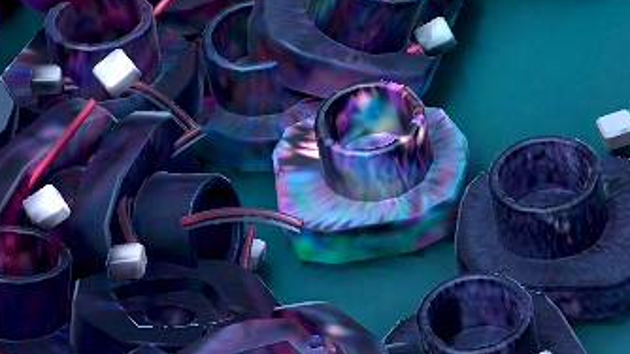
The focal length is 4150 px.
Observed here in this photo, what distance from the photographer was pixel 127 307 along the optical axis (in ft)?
1.681

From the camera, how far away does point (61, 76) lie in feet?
1.782

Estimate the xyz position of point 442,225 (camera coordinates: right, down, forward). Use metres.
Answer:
(0.016, 0.006, 0.537)

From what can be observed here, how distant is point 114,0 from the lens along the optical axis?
550 mm

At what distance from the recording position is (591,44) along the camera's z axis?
1.844ft

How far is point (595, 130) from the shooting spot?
0.550 meters

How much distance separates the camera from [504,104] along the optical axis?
1.824 ft

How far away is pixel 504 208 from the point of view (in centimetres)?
52.1

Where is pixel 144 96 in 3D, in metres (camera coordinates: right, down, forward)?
(-0.022, -0.010, 0.541)

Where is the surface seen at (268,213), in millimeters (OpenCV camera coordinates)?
(-6, 4, 496)

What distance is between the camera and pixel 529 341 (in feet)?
1.661

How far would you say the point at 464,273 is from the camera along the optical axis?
0.513 metres

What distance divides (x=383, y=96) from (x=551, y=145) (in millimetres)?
25
